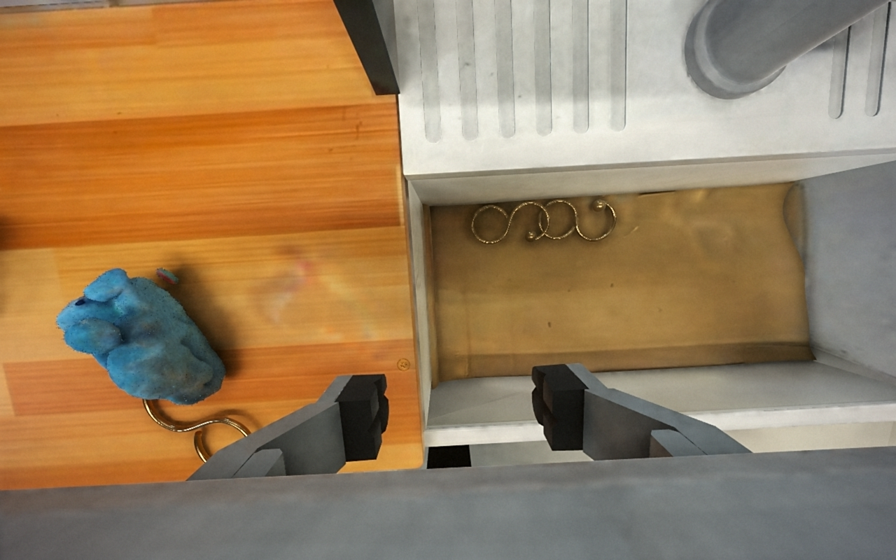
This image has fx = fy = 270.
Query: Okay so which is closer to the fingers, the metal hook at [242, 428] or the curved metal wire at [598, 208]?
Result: metal hook
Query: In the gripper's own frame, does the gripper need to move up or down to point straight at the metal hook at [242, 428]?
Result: down
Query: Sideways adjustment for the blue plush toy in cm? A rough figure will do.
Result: left 14
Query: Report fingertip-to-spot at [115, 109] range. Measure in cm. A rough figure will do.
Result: 21
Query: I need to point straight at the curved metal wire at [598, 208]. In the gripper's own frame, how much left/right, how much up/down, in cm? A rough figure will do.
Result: right 13, up 8
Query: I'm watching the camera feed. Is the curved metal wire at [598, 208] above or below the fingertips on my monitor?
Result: above
